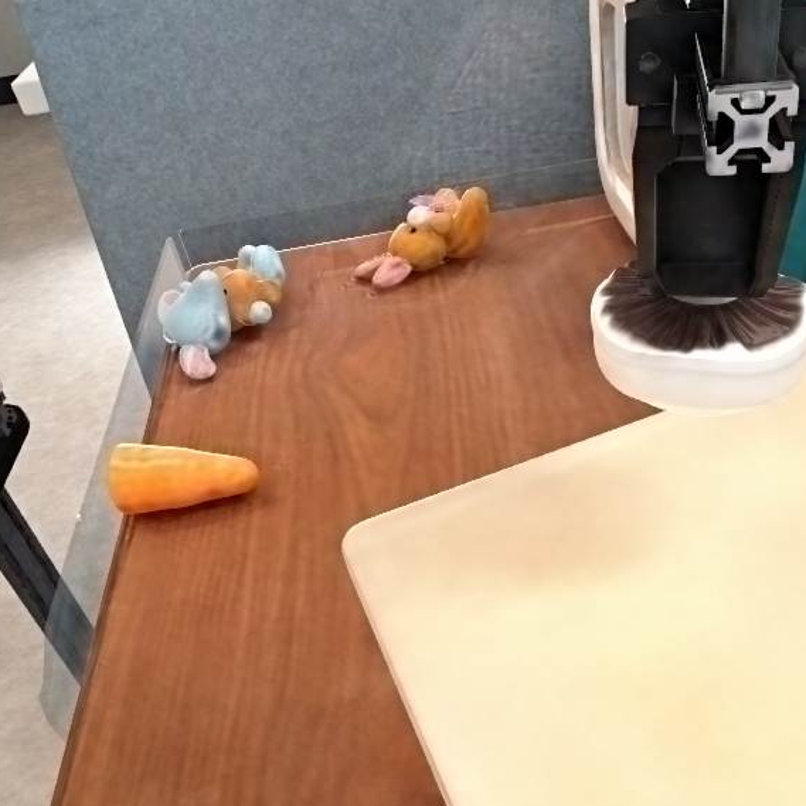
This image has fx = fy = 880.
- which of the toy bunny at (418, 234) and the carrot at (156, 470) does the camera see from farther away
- Farther: the toy bunny
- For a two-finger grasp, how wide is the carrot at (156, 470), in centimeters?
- Somewhere near 2.6 centimetres.
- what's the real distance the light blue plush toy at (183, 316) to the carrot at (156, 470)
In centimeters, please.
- Around 13.8 centimetres.
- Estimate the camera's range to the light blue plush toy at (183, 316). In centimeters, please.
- I'd say 47.9 centimetres.
